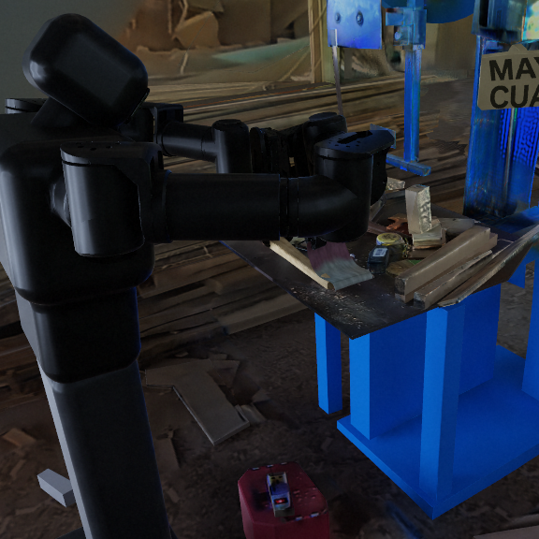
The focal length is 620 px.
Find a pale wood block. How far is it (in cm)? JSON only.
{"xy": [419, 225], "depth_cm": 152.2}
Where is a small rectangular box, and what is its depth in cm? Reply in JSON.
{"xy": [278, 490], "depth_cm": 156.1}
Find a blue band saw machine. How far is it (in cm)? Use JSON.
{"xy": [469, 413], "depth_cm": 206.7}
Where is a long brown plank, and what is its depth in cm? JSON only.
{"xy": [458, 293], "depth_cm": 128.1}
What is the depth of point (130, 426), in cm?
107.0
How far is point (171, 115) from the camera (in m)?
1.384
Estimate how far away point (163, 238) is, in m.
0.759
